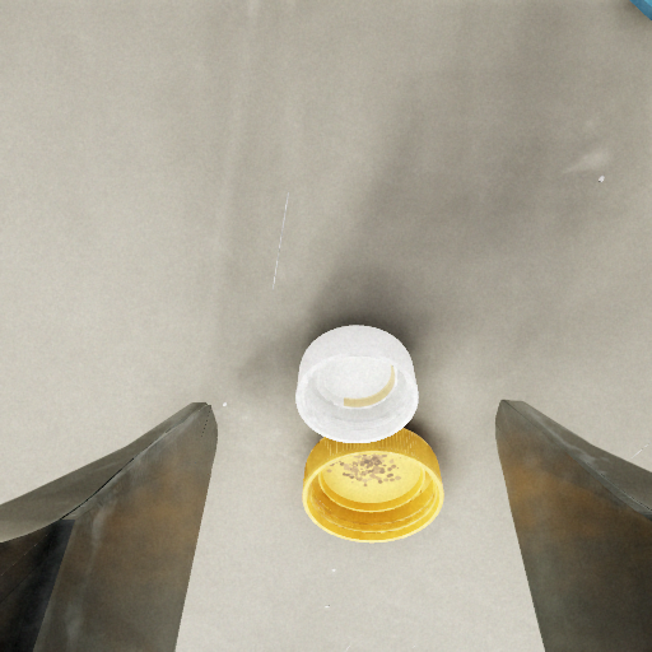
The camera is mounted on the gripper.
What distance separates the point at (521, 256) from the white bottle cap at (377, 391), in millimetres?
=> ~51 millimeters
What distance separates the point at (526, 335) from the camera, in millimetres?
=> ~151 millimeters
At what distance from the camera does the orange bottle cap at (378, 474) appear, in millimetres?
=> ~179 millimeters
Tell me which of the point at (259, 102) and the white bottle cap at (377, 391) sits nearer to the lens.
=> the point at (259, 102)
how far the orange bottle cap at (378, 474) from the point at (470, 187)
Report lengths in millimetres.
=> ~91 millimeters
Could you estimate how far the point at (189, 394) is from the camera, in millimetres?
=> ~165 millimeters
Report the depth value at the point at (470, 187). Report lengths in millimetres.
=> ~129 millimeters
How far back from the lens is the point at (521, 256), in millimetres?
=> ~138 millimeters
